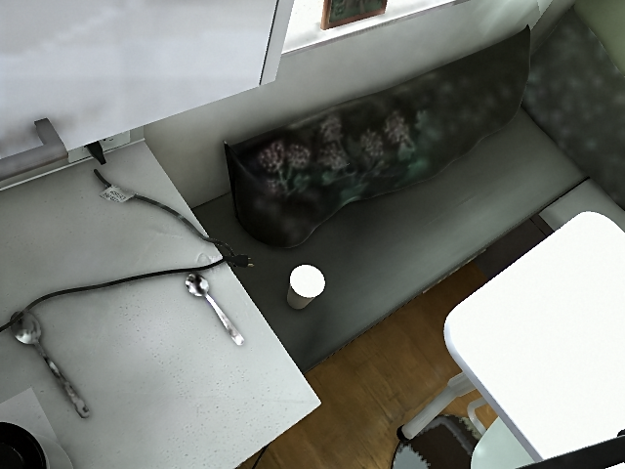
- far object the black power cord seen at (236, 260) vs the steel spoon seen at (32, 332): black power cord
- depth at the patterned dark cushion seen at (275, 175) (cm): 133
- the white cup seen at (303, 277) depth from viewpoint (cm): 138
